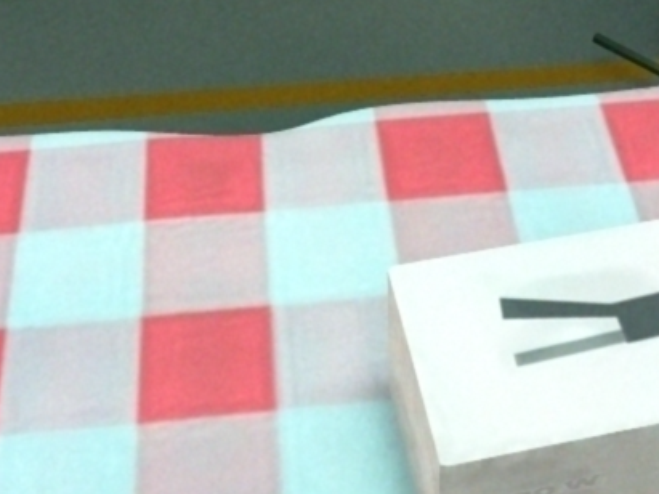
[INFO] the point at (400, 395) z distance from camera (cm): 32.0
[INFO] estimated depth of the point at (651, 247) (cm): 30.2
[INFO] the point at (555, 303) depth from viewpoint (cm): 29.3
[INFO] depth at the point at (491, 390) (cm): 27.7
